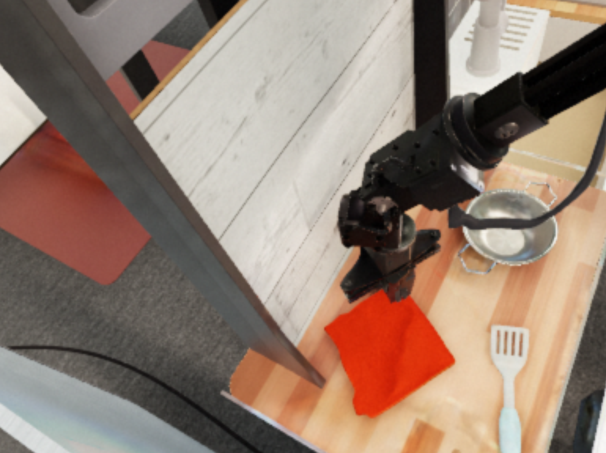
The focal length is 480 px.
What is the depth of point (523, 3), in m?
0.764
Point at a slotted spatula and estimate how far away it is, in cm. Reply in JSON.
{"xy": [509, 442], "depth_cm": 41.2}
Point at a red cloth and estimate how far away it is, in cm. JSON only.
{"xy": [375, 327], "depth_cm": 49.0}
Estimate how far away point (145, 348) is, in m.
1.094
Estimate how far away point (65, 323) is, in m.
1.162
